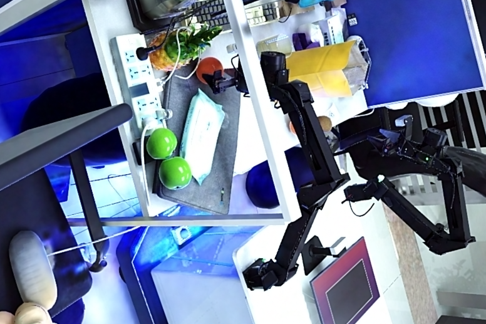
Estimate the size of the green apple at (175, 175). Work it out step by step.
True span ≈ 7.8 cm
Edge pixels: (175, 157), (175, 189)
Span in pixels = 189 − 157 = 32 px
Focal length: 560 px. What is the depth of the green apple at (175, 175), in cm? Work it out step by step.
Depth = focal length × true span / span in pixels = 560 × 7.8 / 32 = 136.5 cm
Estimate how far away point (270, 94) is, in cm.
138.8
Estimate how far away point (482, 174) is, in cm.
242.1
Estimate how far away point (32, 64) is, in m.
2.07
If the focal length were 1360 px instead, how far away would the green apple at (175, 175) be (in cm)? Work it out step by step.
Depth = focal length × true span / span in pixels = 1360 × 7.8 / 32 = 331.5 cm
